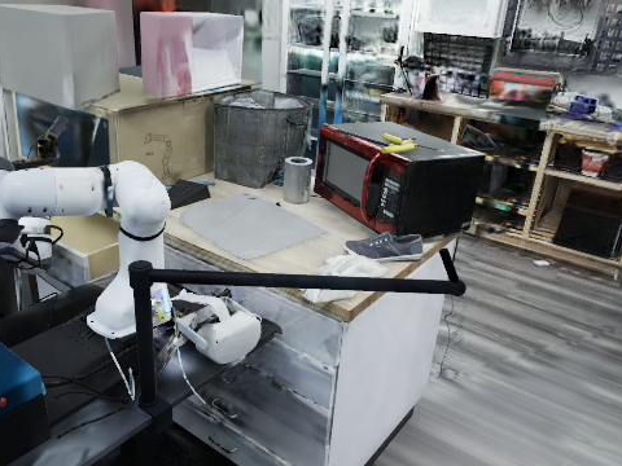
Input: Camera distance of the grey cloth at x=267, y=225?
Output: 6.0 ft
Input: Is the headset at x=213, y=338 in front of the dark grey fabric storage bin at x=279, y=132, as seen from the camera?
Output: Yes
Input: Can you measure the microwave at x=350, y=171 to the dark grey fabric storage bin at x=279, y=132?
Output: 1.3 ft
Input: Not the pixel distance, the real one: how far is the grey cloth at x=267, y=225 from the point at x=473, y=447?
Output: 4.0 ft
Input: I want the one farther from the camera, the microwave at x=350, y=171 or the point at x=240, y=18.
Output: The point at x=240, y=18
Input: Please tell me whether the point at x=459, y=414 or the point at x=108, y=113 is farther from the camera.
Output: The point at x=459, y=414
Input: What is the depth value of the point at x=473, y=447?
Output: 7.1 ft
